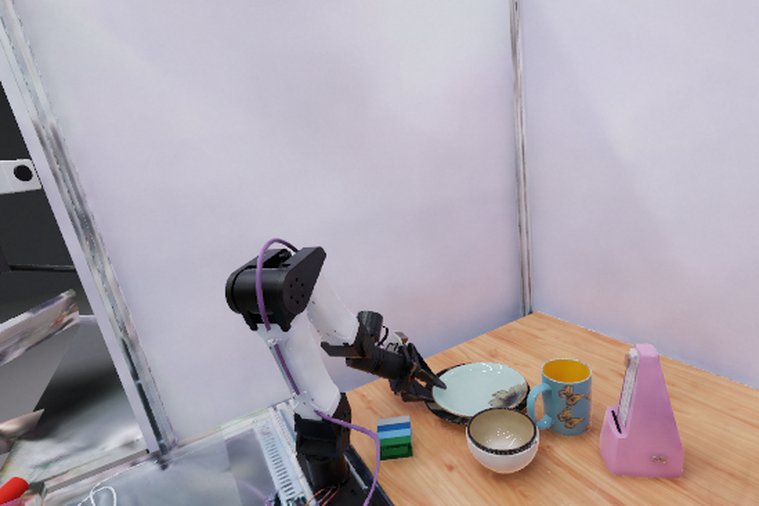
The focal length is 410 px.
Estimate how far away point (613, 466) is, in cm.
64.4
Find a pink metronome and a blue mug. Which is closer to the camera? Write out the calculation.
Pink metronome: pixel (646, 412), depth ≈ 61.4 cm
Blue mug: pixel (571, 386), depth ≈ 69.8 cm
Depths: 61.4 < 69.8
Answer: pink metronome
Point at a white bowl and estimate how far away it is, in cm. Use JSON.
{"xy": [503, 461], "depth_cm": 62.9}
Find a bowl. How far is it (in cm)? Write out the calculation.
Pixel: (502, 429)
Opposite edges: (467, 430), (536, 430)
Size in pixels = 536 − 467 = 69 px
Physical size ≈ 11.3 cm
Depth = focal length × physical size ÷ size in pixels = 410 × 11.3 ÷ 69 = 67.1 cm
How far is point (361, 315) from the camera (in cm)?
85.1
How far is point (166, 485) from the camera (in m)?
0.746
